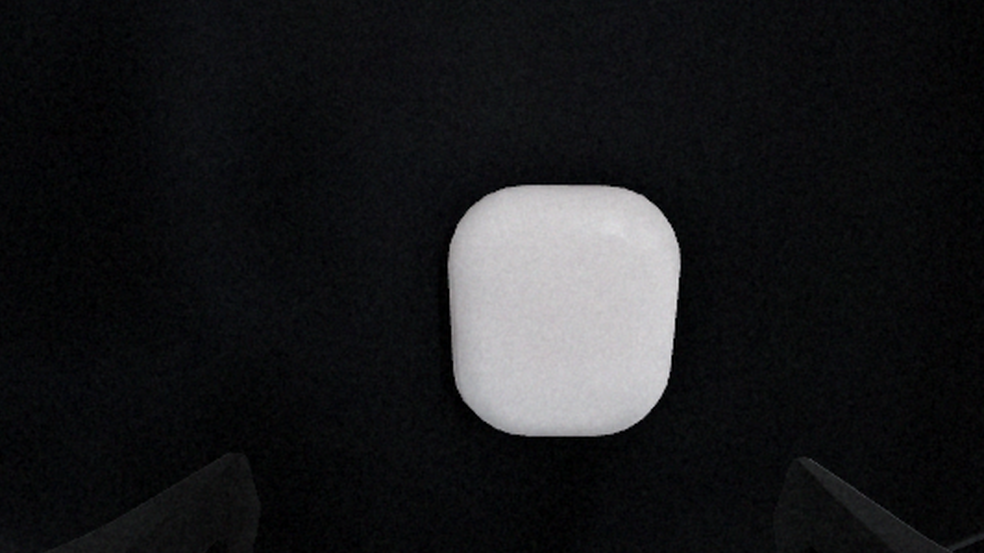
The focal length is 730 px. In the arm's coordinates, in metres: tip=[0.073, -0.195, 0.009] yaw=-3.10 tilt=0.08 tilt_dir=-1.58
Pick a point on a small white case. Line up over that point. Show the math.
Small white case: pixel (552, 356)
Going straight down, the gripper lands at: (521, 345)
Error right in the picture: about 0.006 m
Error up in the picture: about -0.002 m
Picture right, in the arm's axes = (cos(yaw), sin(yaw)) = (cos(-3.10), sin(-3.10)) = (-0.999, -0.042)
Picture up, in the arm's axes = (-sin(yaw), cos(yaw)) = (0.042, -0.999)
Move = error right * picture right + error up * picture up = 0.006 * (-0.999, -0.042) + (-0.002) * (0.042, -0.999) = (-0.006, 0.002) m
Goal = tip + move = (0.073, -0.195) + (-0.006, 0.002) = (0.067, -0.193) m
Length of the move = sqrt((-0.006)^2 + 0.002^2) = 0.006 m
Lined up already (within 0.02 m)? 0.006 < 0.02, so yes
